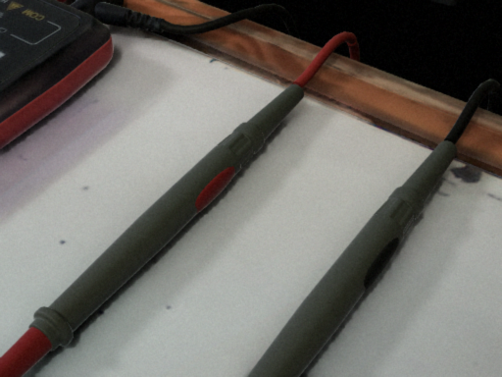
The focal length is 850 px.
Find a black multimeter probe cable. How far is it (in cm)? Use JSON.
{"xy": [262, 9], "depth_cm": 28.7}
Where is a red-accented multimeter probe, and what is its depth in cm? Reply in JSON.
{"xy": [108, 268], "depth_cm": 20.3}
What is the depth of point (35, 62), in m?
0.252
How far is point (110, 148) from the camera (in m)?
0.249
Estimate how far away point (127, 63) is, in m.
0.280
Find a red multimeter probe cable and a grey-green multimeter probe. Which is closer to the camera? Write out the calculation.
Red multimeter probe cable: at (298, 81), depth ≈ 25.6 cm
Grey-green multimeter probe: at (314, 320), depth ≈ 18.9 cm
Depths: 18.9 < 25.6
Answer: grey-green multimeter probe
